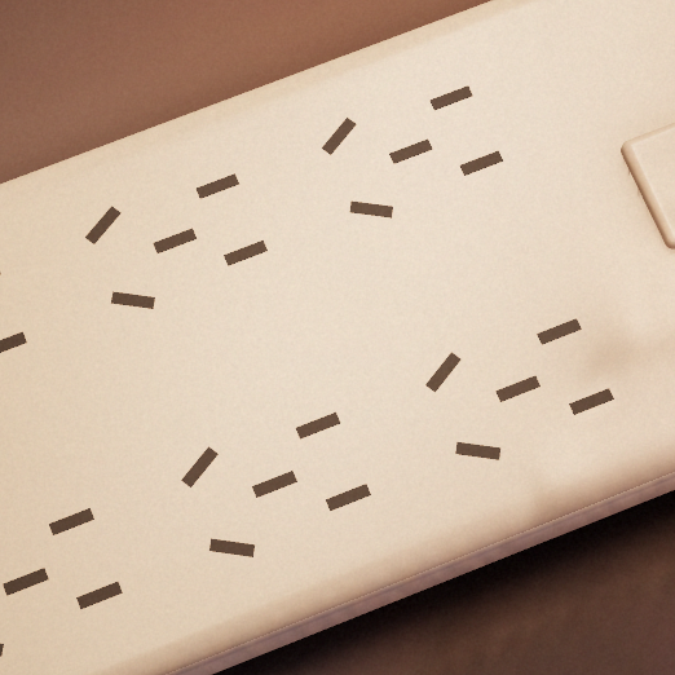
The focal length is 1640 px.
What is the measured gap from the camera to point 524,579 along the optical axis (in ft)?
0.93

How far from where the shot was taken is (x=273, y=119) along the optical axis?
27.7cm

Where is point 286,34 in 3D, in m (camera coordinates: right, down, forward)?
(-0.010, -0.057, 0.313)

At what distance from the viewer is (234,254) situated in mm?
270

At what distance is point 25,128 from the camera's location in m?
0.31

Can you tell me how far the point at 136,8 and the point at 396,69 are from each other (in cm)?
6.0

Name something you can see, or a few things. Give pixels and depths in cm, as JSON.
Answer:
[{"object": "white power strip", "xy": [539, 335], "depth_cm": 26.8}]

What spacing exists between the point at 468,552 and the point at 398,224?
0.181 ft

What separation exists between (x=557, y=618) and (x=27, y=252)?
10.9 cm

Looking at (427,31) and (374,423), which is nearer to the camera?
(374,423)

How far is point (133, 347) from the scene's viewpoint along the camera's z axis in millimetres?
265

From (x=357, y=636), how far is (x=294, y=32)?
0.11m

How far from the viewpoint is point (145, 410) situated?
262 millimetres

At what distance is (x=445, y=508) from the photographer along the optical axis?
0.26m

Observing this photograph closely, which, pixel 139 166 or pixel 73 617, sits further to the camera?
pixel 139 166

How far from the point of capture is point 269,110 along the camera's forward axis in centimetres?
27.8

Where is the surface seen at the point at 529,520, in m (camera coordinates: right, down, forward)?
(0.030, 0.029, 0.260)
